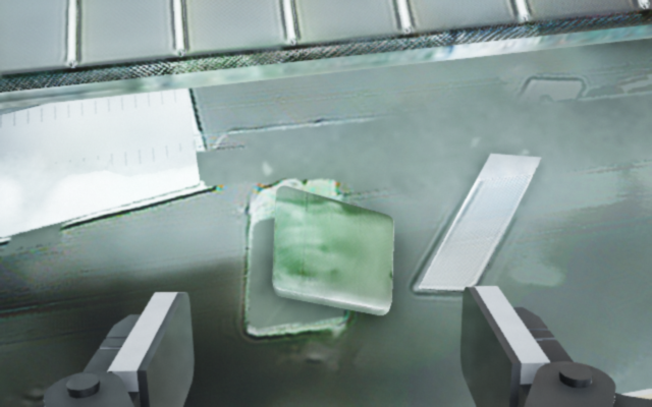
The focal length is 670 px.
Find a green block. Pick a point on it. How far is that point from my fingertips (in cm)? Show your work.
Where the fingertips would meet: at (326, 330), depth ~ 15.1 cm
Green block: at (336, 258), depth ~ 21.8 cm
Forward = object depth - fingertip depth = 21.8 - 15.1 = 6.7 cm
Right of the fingertips ~ 0.3 cm
Down from the fingertips ~ -1.1 cm
Total distance = sqrt(forward**2 + right**2 + down**2) = sqrt(6.7**2 + 0.3**2 + (-1.1)**2) = 6.8 cm
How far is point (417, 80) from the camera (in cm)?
26.1
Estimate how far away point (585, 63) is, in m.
0.265
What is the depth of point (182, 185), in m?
0.240
